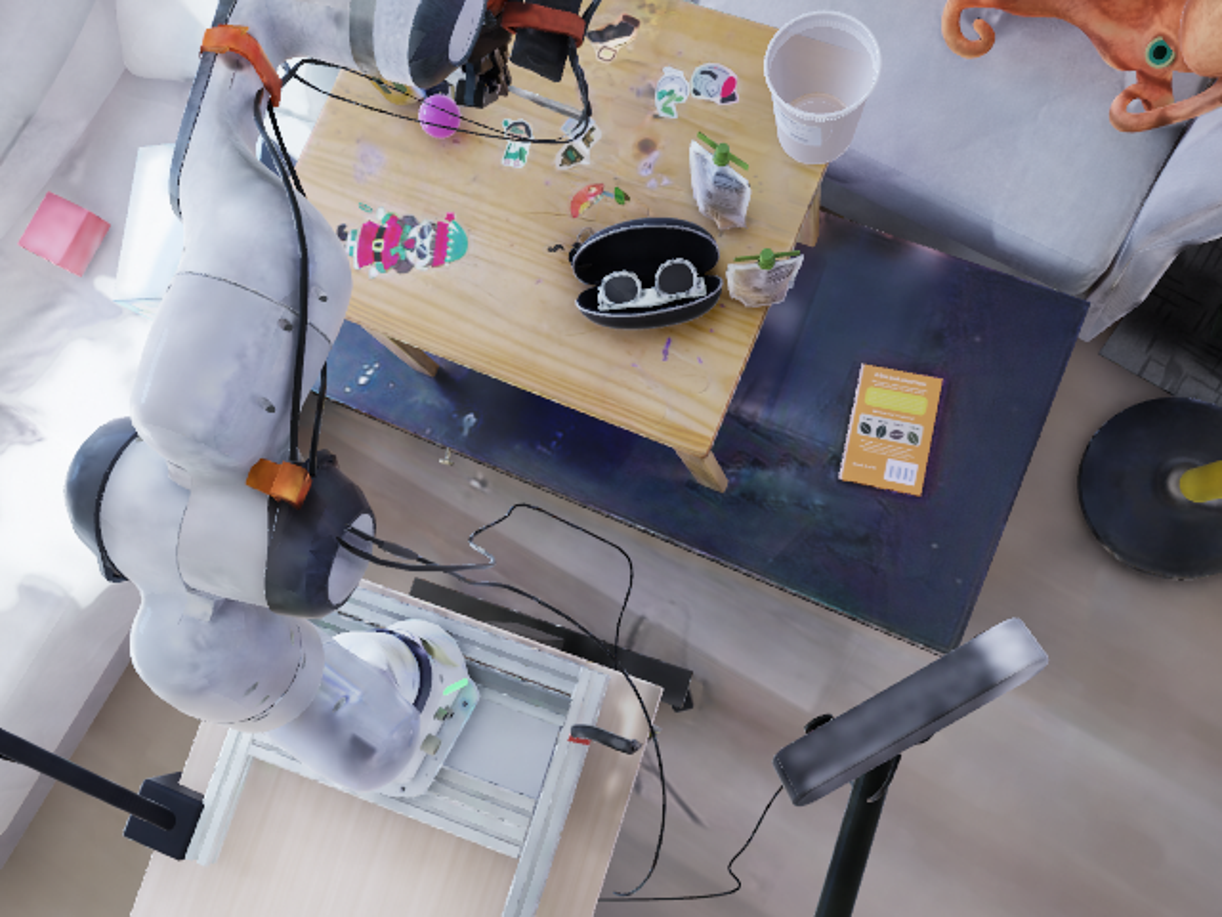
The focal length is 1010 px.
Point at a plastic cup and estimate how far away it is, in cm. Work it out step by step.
Pixel: (850, 69)
Endpoints: (784, 152), (844, 13)
Size in the image = sqrt((844 - 784)**2 + (152 - 13)**2) = 151 px
Actual size ~ 16.1 cm
Distance from the camera = focal length * actual size / size in the image = 1010 * 16.1 / 151 = 107.7 cm
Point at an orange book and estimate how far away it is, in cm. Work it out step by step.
Pixel: (905, 436)
Endpoints: (879, 487), (902, 370)
Size in the image = sqrt((902 - 879)**2 + (487 - 370)**2) = 119 px
Actual size ~ 19.2 cm
Distance from the camera = focal length * actual size / size in the image = 1010 * 19.2 / 119 = 163.0 cm
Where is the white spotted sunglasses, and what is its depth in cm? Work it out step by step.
Pixel: (669, 287)
Endpoints: (598, 297), (696, 275)
Size in the image = sqrt((696 - 598)**2 + (297 - 275)**2) = 100 px
Actual size ~ 11.2 cm
Distance from the camera = focal length * actual size / size in the image = 1010 * 11.2 / 100 = 113.1 cm
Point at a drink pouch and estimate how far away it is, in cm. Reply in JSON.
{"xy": [726, 207], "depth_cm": 111.5}
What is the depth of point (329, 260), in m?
0.665
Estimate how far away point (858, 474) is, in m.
1.600
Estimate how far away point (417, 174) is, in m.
1.219
